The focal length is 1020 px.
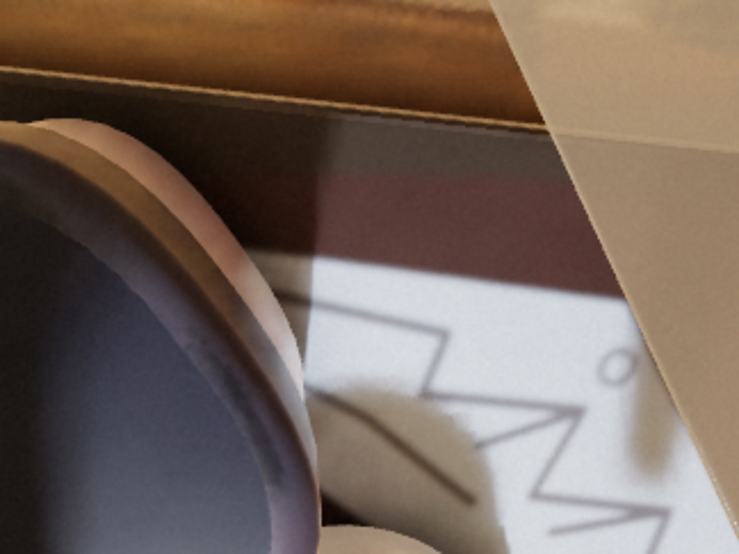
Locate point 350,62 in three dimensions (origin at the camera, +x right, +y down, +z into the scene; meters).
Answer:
(-0.003, -0.030, 0.147)

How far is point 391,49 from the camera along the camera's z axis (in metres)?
0.147

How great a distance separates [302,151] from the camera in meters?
0.135

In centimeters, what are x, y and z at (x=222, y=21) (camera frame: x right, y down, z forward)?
(-2.1, -3.6, 14.4)

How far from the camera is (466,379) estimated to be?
144mm

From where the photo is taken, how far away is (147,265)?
88 millimetres

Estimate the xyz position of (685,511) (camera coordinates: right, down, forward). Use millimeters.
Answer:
(46, 34, 151)

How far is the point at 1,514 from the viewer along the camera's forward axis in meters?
0.090

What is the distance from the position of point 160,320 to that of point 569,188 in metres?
0.069

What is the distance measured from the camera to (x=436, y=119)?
0.136 meters

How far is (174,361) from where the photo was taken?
89mm

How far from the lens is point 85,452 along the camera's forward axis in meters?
0.090

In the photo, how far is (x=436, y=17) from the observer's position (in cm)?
14.7
